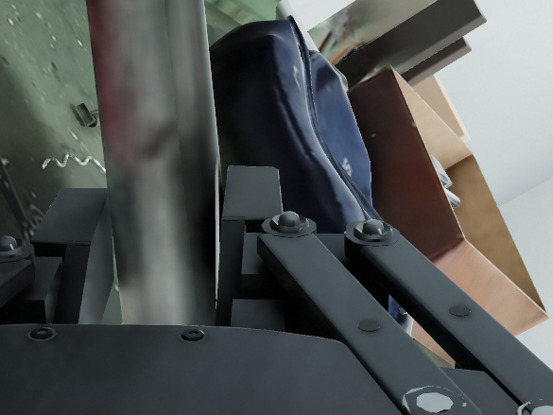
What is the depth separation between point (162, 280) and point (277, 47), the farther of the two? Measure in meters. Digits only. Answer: 0.489
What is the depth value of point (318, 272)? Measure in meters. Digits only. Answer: 0.127
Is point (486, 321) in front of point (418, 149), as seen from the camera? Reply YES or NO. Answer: YES
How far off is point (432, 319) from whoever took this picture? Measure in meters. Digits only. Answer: 0.118
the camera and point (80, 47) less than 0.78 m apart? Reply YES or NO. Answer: YES
